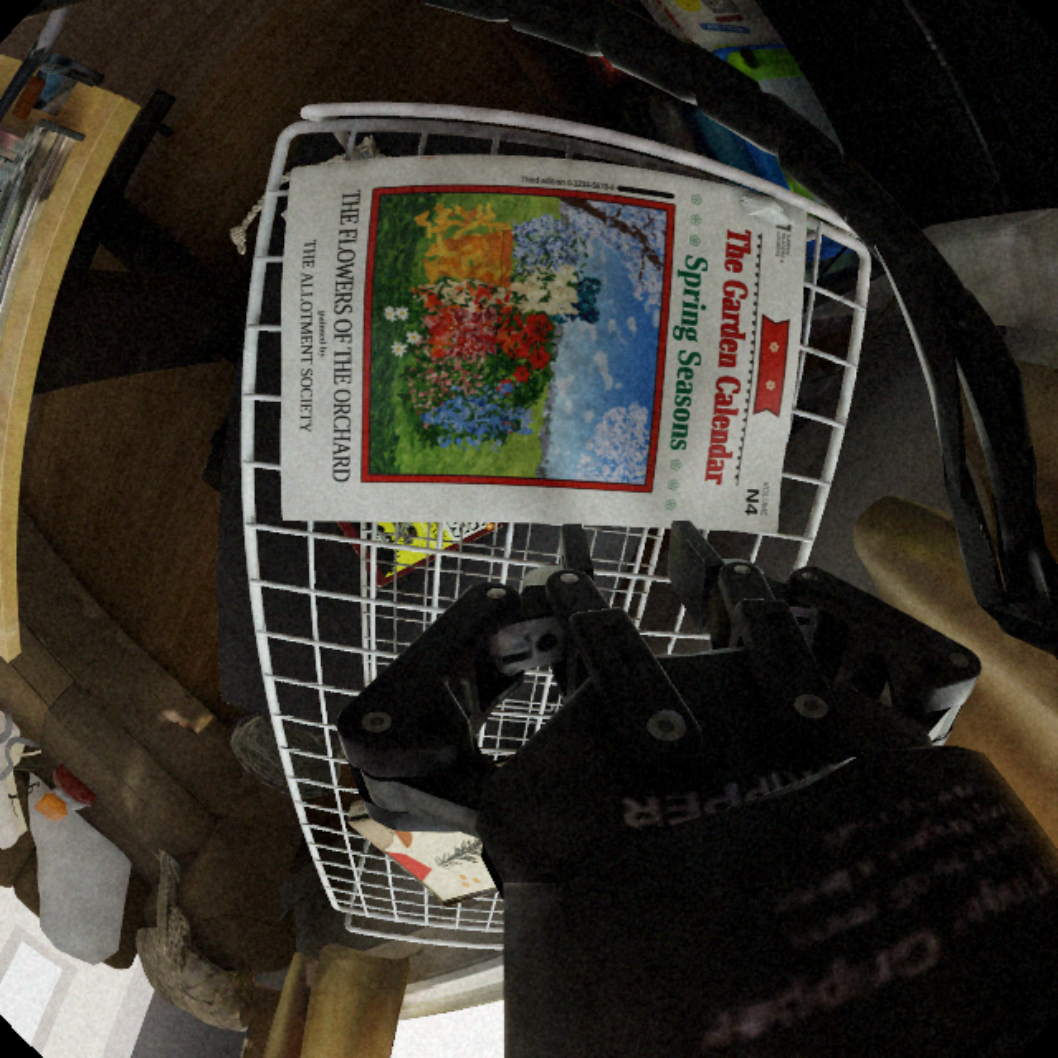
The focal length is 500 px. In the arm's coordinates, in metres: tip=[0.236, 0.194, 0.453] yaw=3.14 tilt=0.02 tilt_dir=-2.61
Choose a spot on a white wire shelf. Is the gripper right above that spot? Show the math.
White wire shelf: pixel (318, 114)
Where the gripper would land: (547, 406)
Error right in the image ≈ -0.100 m
Error up in the image ≈ 0.162 m
Image right, in the arm's axes = (cos(yaw), sin(yaw)) = (cos(3.14), sin(3.14)) = (-1.000, 0.002)
Image up, in the arm's axes = (-sin(yaw), cos(yaw)) = (-0.002, -1.000)
Move = error right × image right + error up × image up = -0.100 × (-1.000, 0.002) + 0.162 × (-0.002, -1.000) = (0.100, -0.162) m
New position = tip + move = (0.236, 0.194) + (0.100, -0.162) = (0.336, 0.032) m
Distance to move = √(0.100² + (-0.162)²) = 0.190 m
Lined up (within 0.02 m)? 0.190 ≥ 0.02, so no
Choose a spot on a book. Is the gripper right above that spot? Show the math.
Book: pixel (566, 336)
Where the gripper would land: (547, 406)
Error right in the image ≈ -0.017 m (measured parallel to the ground, though from here the point appears right of the landing spot)
Error up in the image ≈ 0.072 m
Image right, in the arm's axes = (cos(yaw), sin(yaw)) = (cos(3.14), sin(3.14)) = (-1.000, 0.002)
Image up, in the arm's axes = (-sin(yaw), cos(yaw)) = (-0.002, -1.000)
Move = error right × image right + error up × image up = -0.017 × (-1.000, 0.002) + 0.072 × (-0.002, -1.000) = (0.017, -0.072) m
New position = tip + move = (0.236, 0.194) + (0.017, -0.072) = (0.253, 0.122) m
Distance to move = √(0.017² + (-0.072)²) = 0.074 m
Lined up (within 0.02 m)? 0.074 ≥ 0.02, so no
